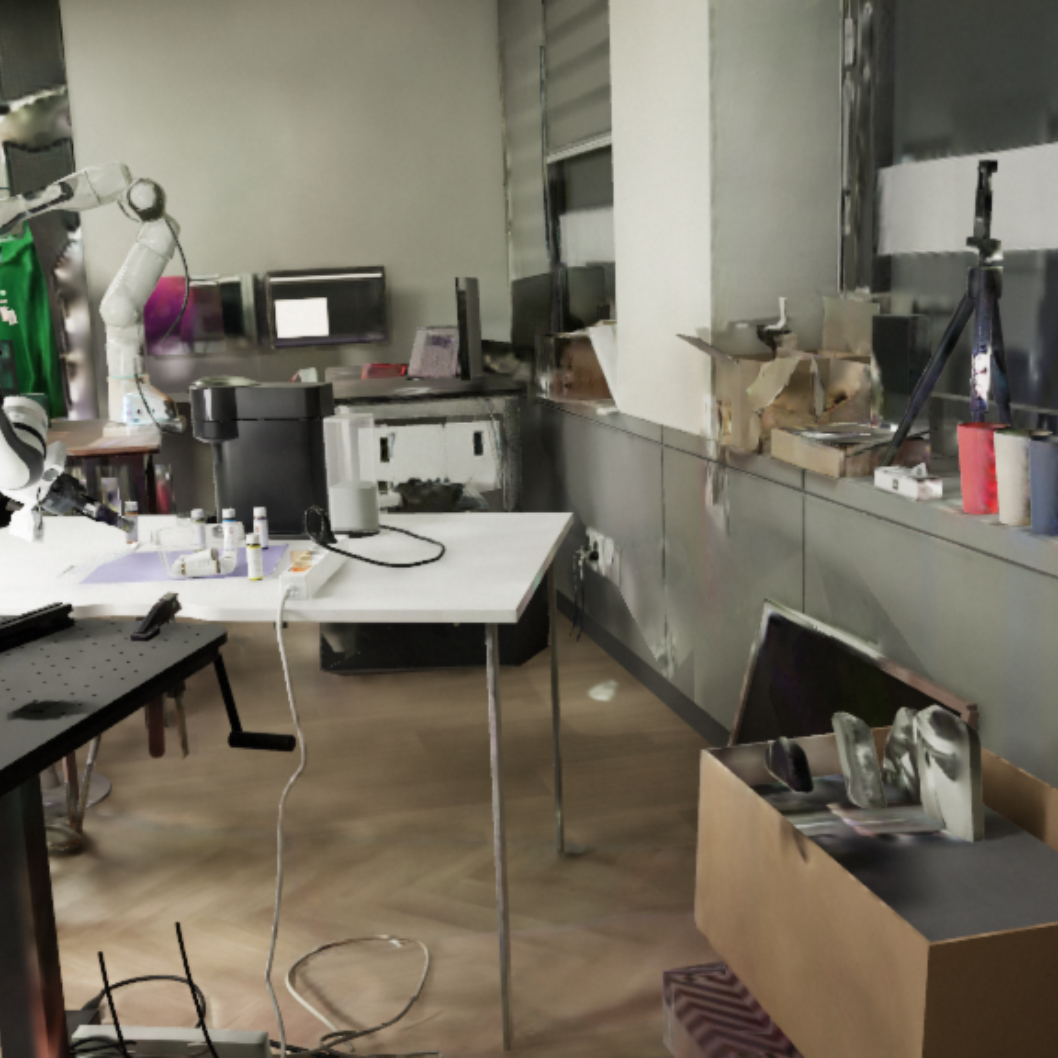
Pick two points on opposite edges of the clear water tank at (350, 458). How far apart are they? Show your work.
Real size ≈ 22.4 cm
Opposite edges: (348, 413), (355, 530)
Size in pixels = √((355 - 348)² + (530 - 413)²) = 117 px
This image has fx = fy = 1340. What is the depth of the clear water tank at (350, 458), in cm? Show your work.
Distance = focal length · real size / size in pixels = 1340 · 22.4 / 117 = 256.5 cm
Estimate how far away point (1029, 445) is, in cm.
206.1
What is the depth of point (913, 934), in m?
1.48
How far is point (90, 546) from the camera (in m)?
2.61
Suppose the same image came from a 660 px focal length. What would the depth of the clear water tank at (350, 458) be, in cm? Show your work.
Distance = focal length · real size / size in pixels = 660 · 22.4 / 117 = 126.4 cm
